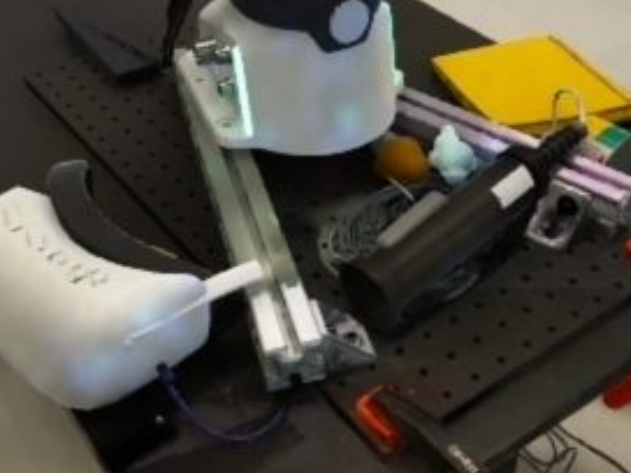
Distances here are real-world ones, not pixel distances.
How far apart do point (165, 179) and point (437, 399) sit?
33.8cm

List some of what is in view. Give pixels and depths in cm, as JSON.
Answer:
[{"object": "black cylinder", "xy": [402, 274], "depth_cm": 59.8}, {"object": "orange-brown toy", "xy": [414, 165], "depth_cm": 72.8}, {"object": "headset", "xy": [117, 309], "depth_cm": 53.4}]

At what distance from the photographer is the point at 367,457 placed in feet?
1.796

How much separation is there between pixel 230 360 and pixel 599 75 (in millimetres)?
504

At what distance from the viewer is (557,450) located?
1.398m

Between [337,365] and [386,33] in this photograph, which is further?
[386,33]

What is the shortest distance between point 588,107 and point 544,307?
0.927 feet

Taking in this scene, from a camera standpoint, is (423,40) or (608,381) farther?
(423,40)

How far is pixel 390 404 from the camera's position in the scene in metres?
0.536

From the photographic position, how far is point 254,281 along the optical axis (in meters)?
0.583

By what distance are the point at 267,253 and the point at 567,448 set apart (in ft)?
3.116

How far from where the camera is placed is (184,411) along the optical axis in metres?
0.561

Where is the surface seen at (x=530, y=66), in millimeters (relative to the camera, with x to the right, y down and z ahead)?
(228, -180, 896)

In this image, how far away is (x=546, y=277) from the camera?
0.655 m

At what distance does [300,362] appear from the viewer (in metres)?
0.570

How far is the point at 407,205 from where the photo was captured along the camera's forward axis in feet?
2.350

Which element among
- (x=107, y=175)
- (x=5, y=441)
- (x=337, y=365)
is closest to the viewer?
(x=337, y=365)

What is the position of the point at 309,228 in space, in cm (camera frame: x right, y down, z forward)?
(-0.3, -0.6, 71.5)
